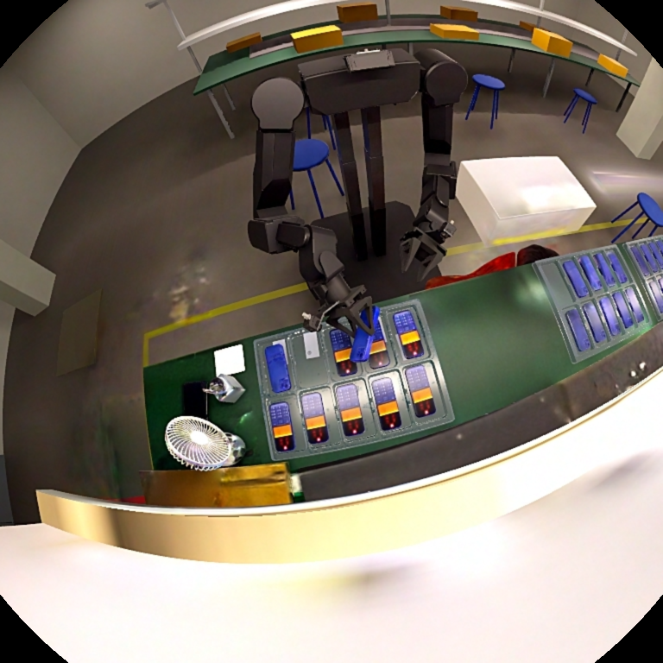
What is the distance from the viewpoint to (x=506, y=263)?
41.82 inches

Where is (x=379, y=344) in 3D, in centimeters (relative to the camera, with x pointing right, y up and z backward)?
(12.2, -3.2, -73.8)

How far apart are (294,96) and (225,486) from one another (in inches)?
38.13

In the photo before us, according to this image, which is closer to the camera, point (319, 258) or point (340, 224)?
point (319, 258)

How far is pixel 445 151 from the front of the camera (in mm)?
738

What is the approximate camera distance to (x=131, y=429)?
5.205 feet

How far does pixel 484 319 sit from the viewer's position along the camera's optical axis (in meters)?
0.73

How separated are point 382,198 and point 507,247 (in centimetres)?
106.7

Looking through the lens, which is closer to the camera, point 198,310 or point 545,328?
point 545,328

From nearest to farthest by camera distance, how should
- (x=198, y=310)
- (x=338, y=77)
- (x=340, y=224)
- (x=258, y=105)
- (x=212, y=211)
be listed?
(x=338, y=77) < (x=258, y=105) < (x=340, y=224) < (x=198, y=310) < (x=212, y=211)

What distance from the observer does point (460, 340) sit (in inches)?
28.44

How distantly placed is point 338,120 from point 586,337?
0.96m

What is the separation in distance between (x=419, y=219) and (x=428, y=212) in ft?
0.10

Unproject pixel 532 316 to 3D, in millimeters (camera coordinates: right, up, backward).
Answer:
(580, 44, -705)

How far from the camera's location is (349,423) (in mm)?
687

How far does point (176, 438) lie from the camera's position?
1.753ft

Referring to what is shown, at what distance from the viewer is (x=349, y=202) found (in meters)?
1.01
